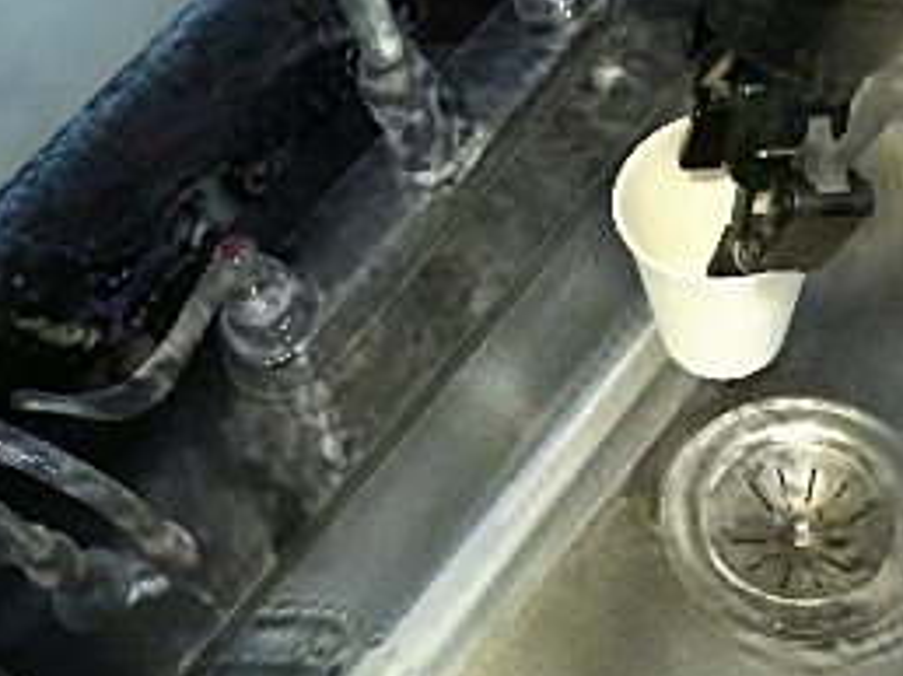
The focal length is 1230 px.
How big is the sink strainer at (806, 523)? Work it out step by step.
Physical size: about 8.4 cm
Endpoints: (707, 523), (896, 523)
Apparent size = 896 - 707 = 189 px
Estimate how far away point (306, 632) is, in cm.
51.8
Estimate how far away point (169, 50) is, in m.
0.504
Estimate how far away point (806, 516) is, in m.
0.605
